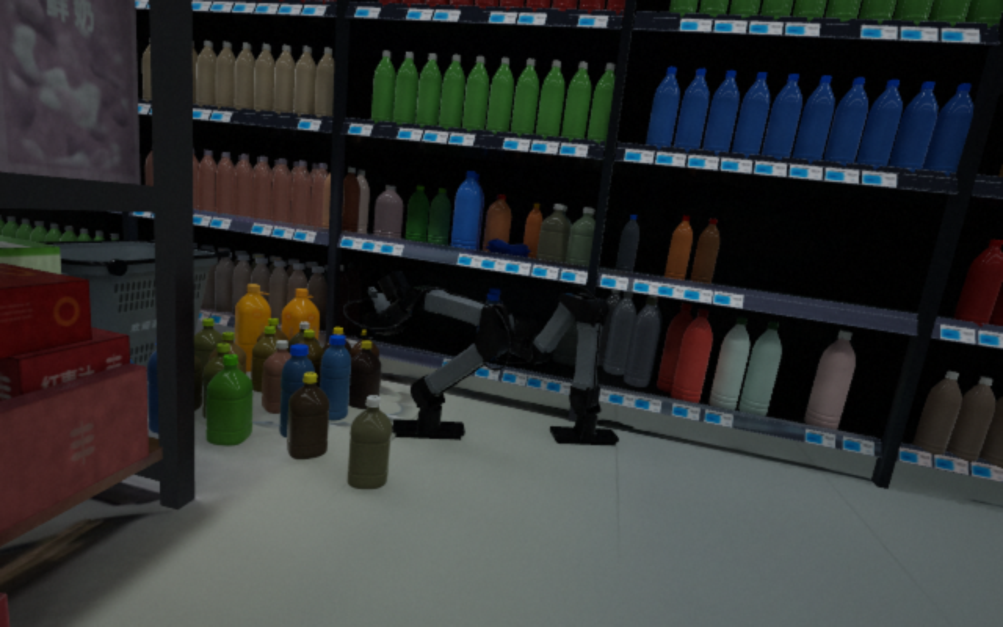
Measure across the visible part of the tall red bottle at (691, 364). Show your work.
Real size: about 27.1 cm
Opposite edges: (684, 401), (702, 316)
Size in pixels = sqrt((702 - 684)^2 + (401 - 316)^2) = 87 px
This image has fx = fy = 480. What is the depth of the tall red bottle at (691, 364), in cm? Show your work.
Distance = focal length * real size / size in pixels = 480 * 27.1 / 87 = 149.5 cm
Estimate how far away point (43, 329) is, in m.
0.72
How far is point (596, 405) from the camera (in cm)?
144.1
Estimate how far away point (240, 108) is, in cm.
168.6
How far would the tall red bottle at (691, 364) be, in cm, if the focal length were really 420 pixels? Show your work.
Distance = focal length * real size / size in pixels = 420 * 27.1 / 87 = 130.8 cm
